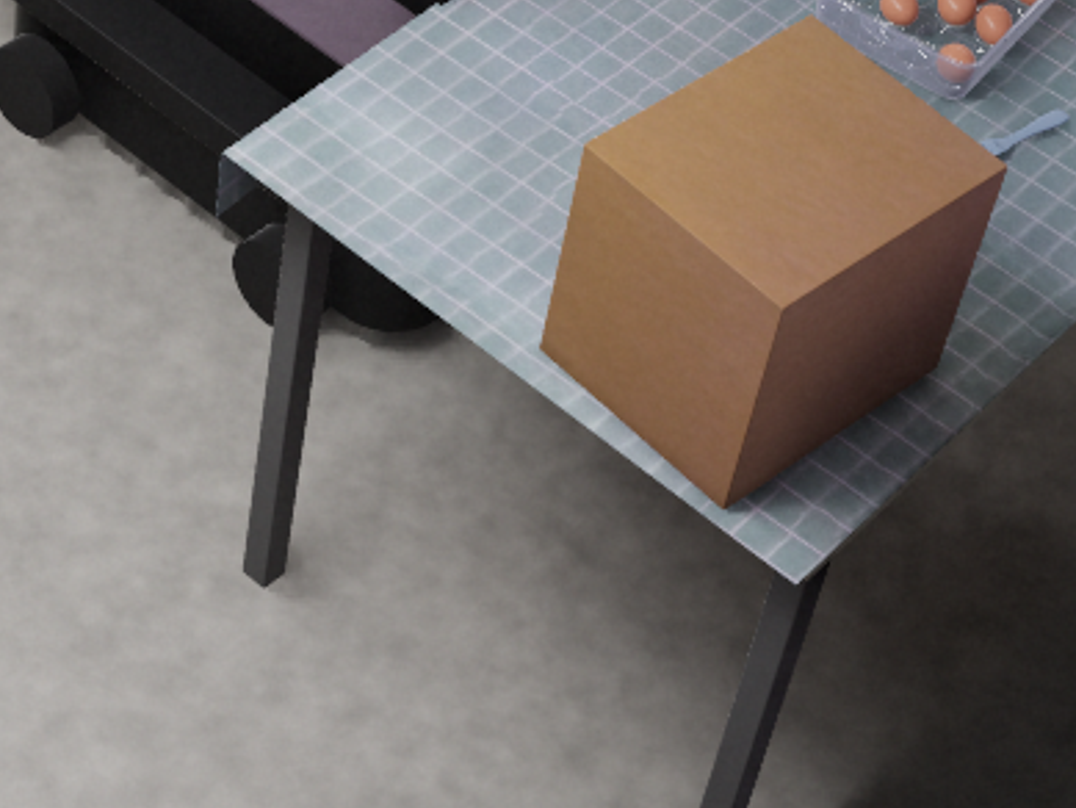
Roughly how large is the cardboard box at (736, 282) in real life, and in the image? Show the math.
Physical span ≈ 43.9 cm
Opposite edges: (619, 417), (906, 88)
Apparent span = √((906 - 619)² + (417 - 88)²) = 437 px
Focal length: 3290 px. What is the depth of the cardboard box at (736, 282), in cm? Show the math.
Depth = focal length · physical span / apparent span = 3290 · 43.9 / 437 = 330.5 cm
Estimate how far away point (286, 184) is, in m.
3.55
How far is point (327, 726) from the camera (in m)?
4.00
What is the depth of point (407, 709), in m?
4.03
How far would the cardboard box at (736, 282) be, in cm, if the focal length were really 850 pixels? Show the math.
Depth = focal length · physical span / apparent span = 850 · 43.9 / 437 = 85.4 cm
